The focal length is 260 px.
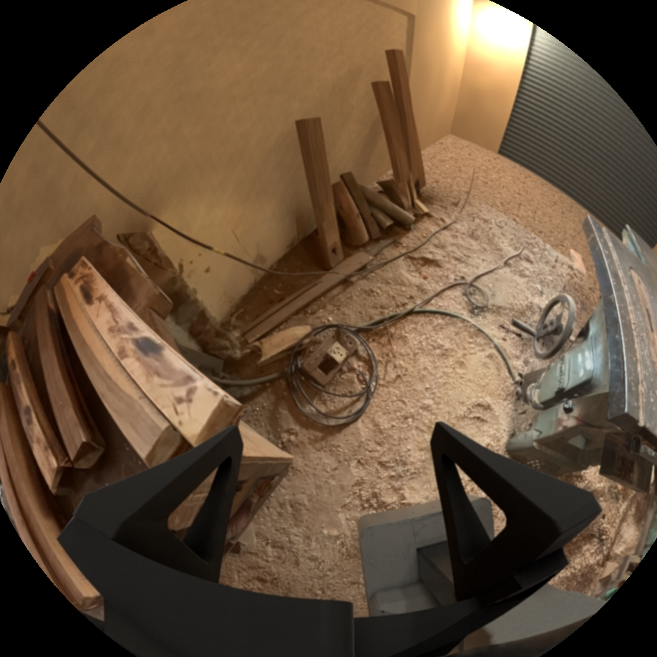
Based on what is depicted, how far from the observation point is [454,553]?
63 millimetres

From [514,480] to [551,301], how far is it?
104.3 centimetres

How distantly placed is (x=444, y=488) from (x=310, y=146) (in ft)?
4.39

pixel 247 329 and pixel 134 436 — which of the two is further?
pixel 247 329

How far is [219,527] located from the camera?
0.242 ft

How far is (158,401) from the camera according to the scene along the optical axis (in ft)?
0.60

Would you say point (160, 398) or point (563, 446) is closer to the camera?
point (160, 398)

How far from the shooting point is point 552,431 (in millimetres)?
650

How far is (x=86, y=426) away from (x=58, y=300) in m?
0.26

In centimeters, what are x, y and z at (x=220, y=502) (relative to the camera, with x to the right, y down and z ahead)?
(-4.5, 6.9, 8.1)

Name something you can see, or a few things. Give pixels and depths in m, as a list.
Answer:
- wooden plank (269, 323): 1.285 m
- leaning timber (407, 162): 1.541 m
- stained handle blank (187, 399): 0.184 m
- wooden handle blank (87, 458): 0.177 m
- brown switch box (322, 365): 1.192 m
- machine hand wheel (552, 328): 0.652 m

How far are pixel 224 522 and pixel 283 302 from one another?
1309 mm

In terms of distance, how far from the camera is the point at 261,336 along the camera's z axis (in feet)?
4.12

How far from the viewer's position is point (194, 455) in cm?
7.2

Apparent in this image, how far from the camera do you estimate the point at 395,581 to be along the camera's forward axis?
1.788 feet

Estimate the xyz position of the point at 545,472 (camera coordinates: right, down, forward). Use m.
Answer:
(1.122, 0.732, 0.838)

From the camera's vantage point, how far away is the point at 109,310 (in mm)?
238

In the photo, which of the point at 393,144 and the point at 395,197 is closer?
the point at 393,144
